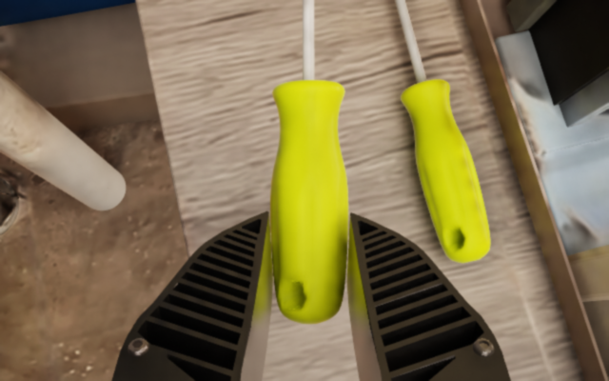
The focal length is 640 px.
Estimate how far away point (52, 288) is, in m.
0.98
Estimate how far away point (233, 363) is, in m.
0.12
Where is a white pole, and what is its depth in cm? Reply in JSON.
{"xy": [42, 131], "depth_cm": 73.5}
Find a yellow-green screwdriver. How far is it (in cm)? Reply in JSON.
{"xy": [321, 279], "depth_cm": 15.2}
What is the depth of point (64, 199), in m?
1.01
